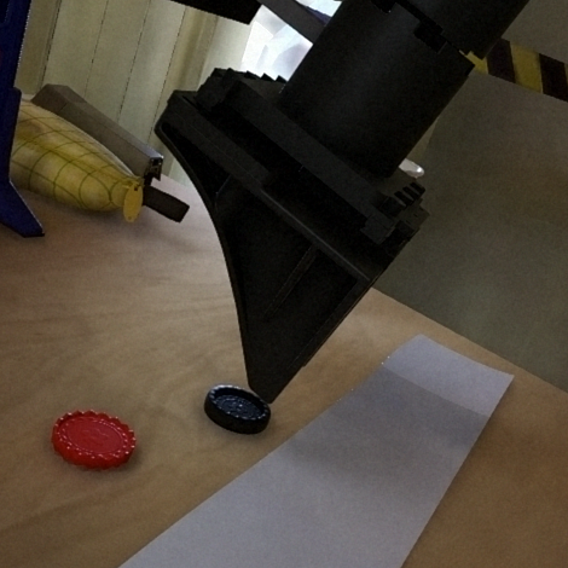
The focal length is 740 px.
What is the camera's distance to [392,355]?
1.587 feet

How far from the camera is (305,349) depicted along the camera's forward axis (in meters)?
0.292

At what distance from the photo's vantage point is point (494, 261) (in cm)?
215.3

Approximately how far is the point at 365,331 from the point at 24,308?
0.234 m

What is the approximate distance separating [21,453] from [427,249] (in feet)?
6.803

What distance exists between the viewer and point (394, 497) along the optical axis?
1.074ft

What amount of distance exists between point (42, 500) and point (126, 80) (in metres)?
1.089

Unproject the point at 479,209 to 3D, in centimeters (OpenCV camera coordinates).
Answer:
(57.1, -21.7, 216.7)

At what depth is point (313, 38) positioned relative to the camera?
289 mm

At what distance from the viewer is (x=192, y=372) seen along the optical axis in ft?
1.230

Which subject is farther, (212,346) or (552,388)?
(552,388)

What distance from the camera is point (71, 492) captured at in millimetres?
262

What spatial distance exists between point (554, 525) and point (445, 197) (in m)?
1.939

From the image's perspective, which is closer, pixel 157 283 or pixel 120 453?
pixel 120 453

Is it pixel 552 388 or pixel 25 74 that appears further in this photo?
pixel 25 74

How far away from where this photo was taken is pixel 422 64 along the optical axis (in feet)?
0.868

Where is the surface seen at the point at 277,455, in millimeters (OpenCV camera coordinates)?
(-3, 76, 326)
